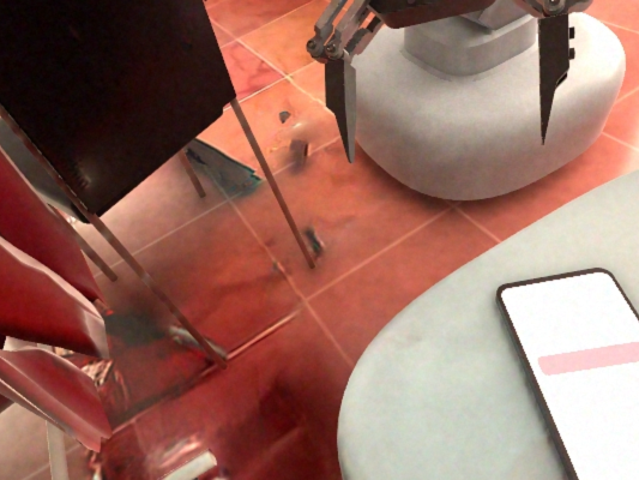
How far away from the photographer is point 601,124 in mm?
1019

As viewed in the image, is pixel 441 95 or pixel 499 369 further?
pixel 441 95

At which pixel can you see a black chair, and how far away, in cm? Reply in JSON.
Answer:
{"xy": [106, 95], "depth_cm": 56.8}

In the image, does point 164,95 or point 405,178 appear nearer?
point 164,95

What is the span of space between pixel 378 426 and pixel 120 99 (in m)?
0.505

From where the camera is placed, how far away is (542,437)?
0.996 ft

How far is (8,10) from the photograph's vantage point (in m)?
0.448

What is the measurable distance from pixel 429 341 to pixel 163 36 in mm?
510

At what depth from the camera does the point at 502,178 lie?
3.198 ft

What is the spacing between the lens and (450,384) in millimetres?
336

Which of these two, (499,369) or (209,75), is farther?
(209,75)

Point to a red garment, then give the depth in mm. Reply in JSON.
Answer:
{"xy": [29, 294], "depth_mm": 325}

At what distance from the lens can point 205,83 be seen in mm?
685

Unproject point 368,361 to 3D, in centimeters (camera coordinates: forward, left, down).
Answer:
(36.7, -3.9, 9.7)

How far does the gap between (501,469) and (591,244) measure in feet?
0.657

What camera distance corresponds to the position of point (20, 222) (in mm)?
528

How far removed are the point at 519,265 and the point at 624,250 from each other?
0.079 meters

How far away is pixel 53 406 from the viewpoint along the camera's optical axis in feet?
0.734

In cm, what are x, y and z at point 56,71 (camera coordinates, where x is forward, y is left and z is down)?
(50.9, 29.8, -19.1)
